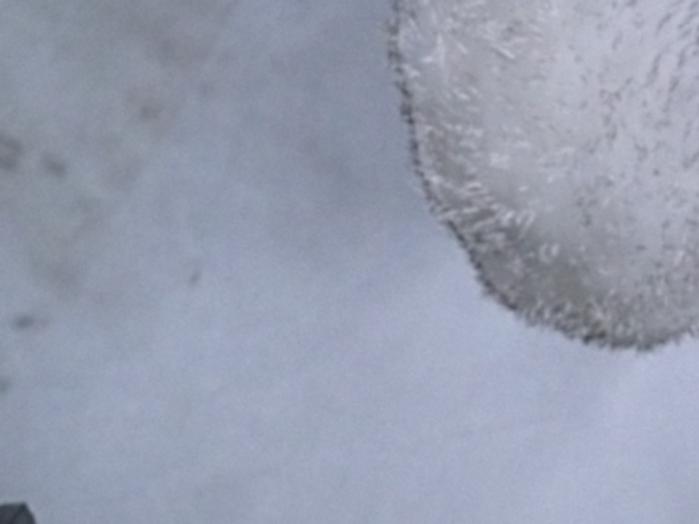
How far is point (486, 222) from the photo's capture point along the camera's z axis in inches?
5.42

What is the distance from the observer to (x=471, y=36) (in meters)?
0.126

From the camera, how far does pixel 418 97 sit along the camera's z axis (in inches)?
5.29

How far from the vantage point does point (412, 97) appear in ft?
0.450

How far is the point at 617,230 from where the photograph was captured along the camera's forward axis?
14.1 centimetres

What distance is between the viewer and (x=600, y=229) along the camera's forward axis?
0.458 feet

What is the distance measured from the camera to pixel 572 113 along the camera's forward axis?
12.9 cm
